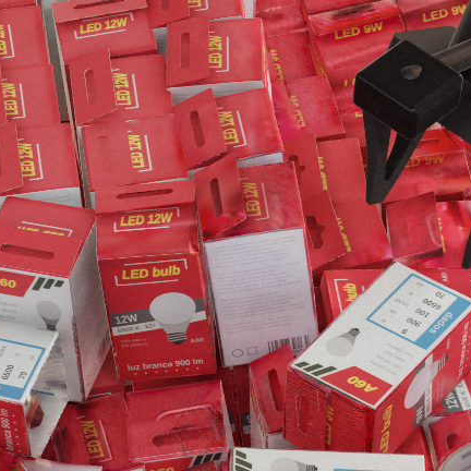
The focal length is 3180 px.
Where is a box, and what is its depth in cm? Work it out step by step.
Location: (236, 254)
Edges: (244, 167), (270, 351)
Size in pixels = √((270 − 244)² + (351 − 167)²) = 186 px
Actual size ≈ 11.2 cm
Depth = focal length × actual size / size in pixels = 3180 × 11.2 / 186 = 191.5 cm
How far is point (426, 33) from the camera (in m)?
1.737
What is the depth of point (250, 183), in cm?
183.6
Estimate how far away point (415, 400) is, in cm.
180.8
